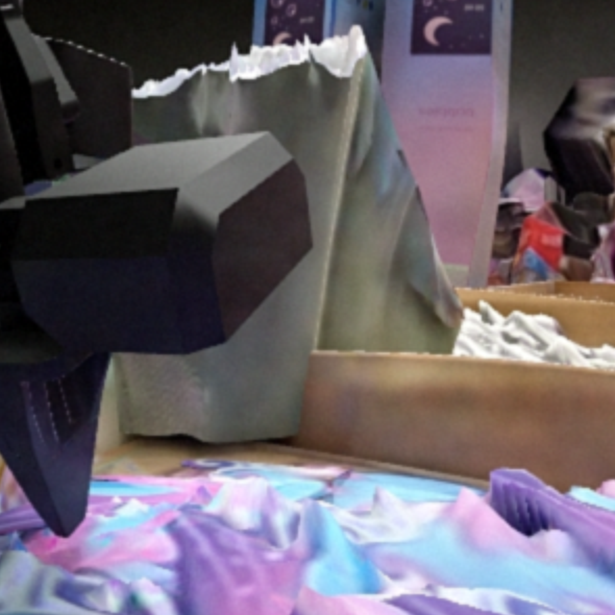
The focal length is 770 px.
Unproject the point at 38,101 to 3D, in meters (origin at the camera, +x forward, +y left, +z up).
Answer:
(0.183, 0.066, 0.050)

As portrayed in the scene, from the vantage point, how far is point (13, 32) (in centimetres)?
18.1

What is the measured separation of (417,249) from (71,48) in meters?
0.235

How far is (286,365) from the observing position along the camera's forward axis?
1.189 ft

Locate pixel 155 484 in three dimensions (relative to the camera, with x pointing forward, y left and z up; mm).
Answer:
(285, 58, -68)

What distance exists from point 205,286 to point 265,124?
0.214 metres

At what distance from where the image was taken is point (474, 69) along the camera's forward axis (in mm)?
787

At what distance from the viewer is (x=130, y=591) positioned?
183 mm

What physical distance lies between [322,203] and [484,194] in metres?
0.476

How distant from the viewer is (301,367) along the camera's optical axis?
0.367 m

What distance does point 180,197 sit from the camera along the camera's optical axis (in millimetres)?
130

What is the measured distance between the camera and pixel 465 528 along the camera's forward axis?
22.6 centimetres

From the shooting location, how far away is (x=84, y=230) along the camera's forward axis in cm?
13.4

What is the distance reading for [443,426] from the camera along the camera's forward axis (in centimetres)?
34.8

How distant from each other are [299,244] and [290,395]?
0.203 meters

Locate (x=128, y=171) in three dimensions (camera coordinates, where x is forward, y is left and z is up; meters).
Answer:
(0.151, 0.036, 0.027)

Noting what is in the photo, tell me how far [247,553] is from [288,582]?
0.022 m
